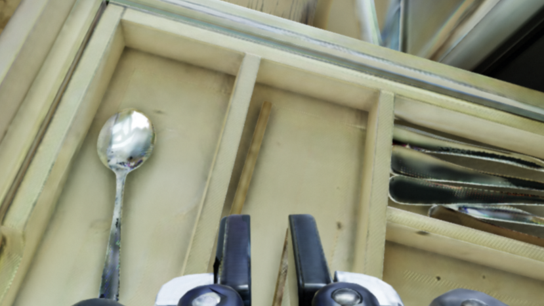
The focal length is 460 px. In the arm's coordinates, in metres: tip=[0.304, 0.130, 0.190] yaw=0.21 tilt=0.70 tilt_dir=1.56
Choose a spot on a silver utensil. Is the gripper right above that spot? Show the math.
Silver utensil: pixel (510, 215)
Spot straight below the gripper: (215, 296)
Error right in the image ≈ 0.203 m
Error up in the image ≈ 0.056 m
Image right, in the arm's axes = (cos(yaw), sin(yaw)) = (cos(0.21), sin(0.21)) = (0.978, 0.208)
Image up, in the arm's axes = (-sin(yaw), cos(yaw)) = (-0.208, 0.978)
Move = error right × image right + error up × image up = 0.203 × (0.978, 0.208) + 0.056 × (-0.208, 0.978) = (0.187, 0.097) m
New position = tip + move = (0.304, 0.130) + (0.187, 0.097) = (0.491, 0.227) m
Distance to move = √(0.187² + 0.097²) = 0.211 m
Lined up (within 0.02 m)? 0.211 ≥ 0.02, so no
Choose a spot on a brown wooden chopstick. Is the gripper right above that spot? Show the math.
Brown wooden chopstick: pixel (239, 194)
Spot straight below the gripper: (215, 296)
Error right in the image ≈ 0.013 m
Error up in the image ≈ 0.061 m
Image right, in the arm's axes = (cos(yaw), sin(yaw)) = (cos(0.21), sin(0.21)) = (0.978, 0.208)
Image up, in the arm's axes = (-sin(yaw), cos(yaw)) = (-0.208, 0.978)
Move = error right × image right + error up × image up = 0.013 × (0.978, 0.208) + 0.061 × (-0.208, 0.978) = (0.000, 0.062) m
New position = tip + move = (0.304, 0.130) + (0.000, 0.062) = (0.304, 0.192) m
Distance to move = √(0.000² + 0.062²) = 0.062 m
Lined up (within 0.02 m)? 0.062 ≥ 0.02, so no
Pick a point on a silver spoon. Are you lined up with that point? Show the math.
Silver spoon: pixel (138, 133)
Spot straight below the gripper: (215, 296)
Error right in the image ≈ -0.054 m
Error up in the image ≈ 0.097 m
Image right, in the arm's axes = (cos(yaw), sin(yaw)) = (cos(0.21), sin(0.21)) = (0.978, 0.208)
Image up, in the arm's axes = (-sin(yaw), cos(yaw)) = (-0.208, 0.978)
Move = error right × image right + error up × image up = -0.054 × (0.978, 0.208) + 0.097 × (-0.208, 0.978) = (-0.073, 0.084) m
New position = tip + move = (0.304, 0.130) + (-0.073, 0.084) = (0.231, 0.214) m
Distance to move = √((-0.073)² + 0.084²) = 0.111 m
Lined up (within 0.02 m)? 0.111 ≥ 0.02, so no
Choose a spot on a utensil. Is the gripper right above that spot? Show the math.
Utensil: pixel (407, 190)
Spot straight below the gripper: (215, 296)
Error right in the image ≈ 0.130 m
Error up in the image ≈ 0.071 m
Image right, in the arm's axes = (cos(yaw), sin(yaw)) = (cos(0.21), sin(0.21)) = (0.978, 0.208)
Image up, in the arm's axes = (-sin(yaw), cos(yaw)) = (-0.208, 0.978)
Move = error right × image right + error up × image up = 0.130 × (0.978, 0.208) + 0.071 × (-0.208, 0.978) = (0.112, 0.096) m
New position = tip + move = (0.304, 0.130) + (0.112, 0.096) = (0.416, 0.226) m
Distance to move = √(0.112² + 0.096²) = 0.148 m
Lined up (within 0.02 m)? 0.148 ≥ 0.02, so no
